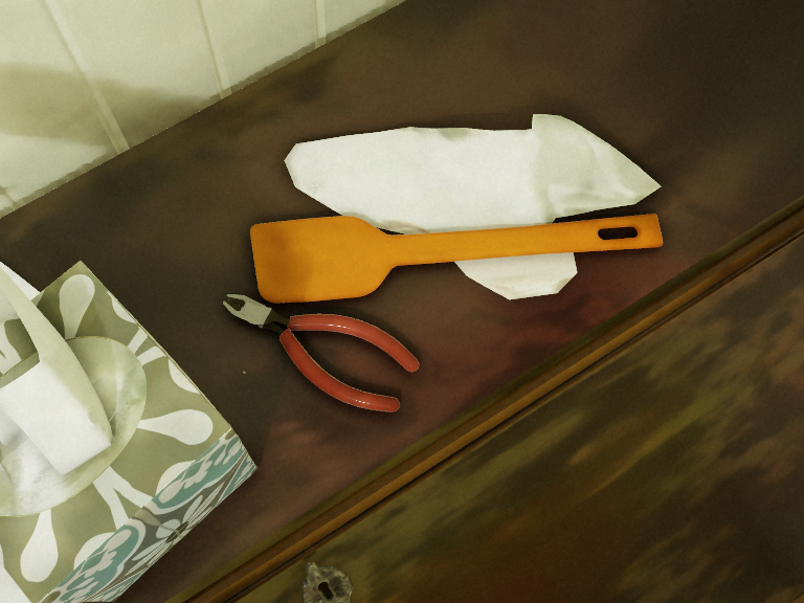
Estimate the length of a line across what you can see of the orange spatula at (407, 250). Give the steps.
Physical size ≈ 25.8 cm
Edge pixels: (254, 265), (659, 228)
Size in the image = √((659 - 254)² + (265 - 228)²) = 407 px
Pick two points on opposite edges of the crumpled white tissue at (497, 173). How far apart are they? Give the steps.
Physical size ≈ 21.0 cm
Edge pixels: (305, 193), (629, 160)
Size in the image = √((629 - 305)² + (193 - 160)²) = 326 px
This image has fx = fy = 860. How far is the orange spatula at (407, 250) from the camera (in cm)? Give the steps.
Distance from the camera = focal length × physical size / size in the image = 860 × 25.8 / 407 = 54.5 cm
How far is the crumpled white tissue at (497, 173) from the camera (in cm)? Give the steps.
Distance from the camera = focal length × physical size / size in the image = 860 × 21.0 / 326 = 55.4 cm
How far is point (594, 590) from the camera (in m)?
0.599
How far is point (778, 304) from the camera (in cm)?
56.7
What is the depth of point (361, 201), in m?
0.557
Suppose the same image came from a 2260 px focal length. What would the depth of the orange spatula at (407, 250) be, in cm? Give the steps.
Distance from the camera = focal length × physical size / size in the image = 2260 × 25.8 / 407 = 143.3 cm
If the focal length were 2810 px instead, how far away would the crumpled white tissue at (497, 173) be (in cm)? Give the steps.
Distance from the camera = focal length × physical size / size in the image = 2810 × 21.0 / 326 = 181.0 cm
